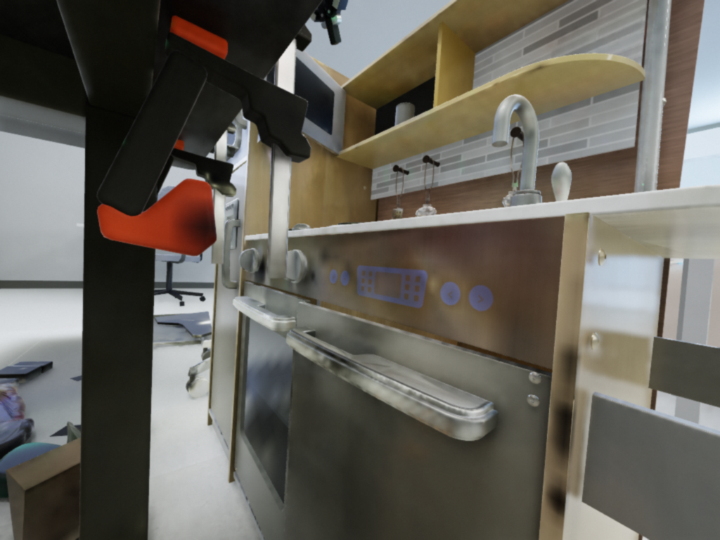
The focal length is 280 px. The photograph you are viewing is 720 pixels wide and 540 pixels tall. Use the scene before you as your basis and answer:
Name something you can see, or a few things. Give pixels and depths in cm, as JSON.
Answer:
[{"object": "tap spout", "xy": [528, 124], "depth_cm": 39.9}, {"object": "tap lever", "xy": [564, 179], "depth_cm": 35.7}, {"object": "dark flat panel", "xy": [194, 327], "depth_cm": 181.9}, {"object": "dark flat blocks", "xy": [27, 371], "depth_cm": 105.7}]

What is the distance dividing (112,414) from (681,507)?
0.417 m

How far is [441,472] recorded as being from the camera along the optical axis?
21.7cm

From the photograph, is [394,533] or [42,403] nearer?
[394,533]

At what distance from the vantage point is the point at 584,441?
0.172 metres

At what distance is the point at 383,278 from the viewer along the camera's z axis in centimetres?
28.4

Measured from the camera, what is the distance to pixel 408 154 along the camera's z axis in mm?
717

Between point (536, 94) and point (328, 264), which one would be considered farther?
point (536, 94)

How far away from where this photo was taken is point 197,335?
1.644 m

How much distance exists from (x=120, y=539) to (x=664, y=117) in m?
0.837

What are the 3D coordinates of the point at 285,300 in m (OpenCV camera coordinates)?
(-0.121, 0.049, 0.456)

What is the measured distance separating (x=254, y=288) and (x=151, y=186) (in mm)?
402

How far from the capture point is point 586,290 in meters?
0.154

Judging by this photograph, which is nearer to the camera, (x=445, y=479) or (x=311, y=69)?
(x=445, y=479)

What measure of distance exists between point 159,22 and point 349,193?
0.611 m

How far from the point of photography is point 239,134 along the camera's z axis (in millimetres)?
689

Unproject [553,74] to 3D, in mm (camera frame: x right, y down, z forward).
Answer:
(272, -276, 398)

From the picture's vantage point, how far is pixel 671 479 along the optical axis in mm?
143
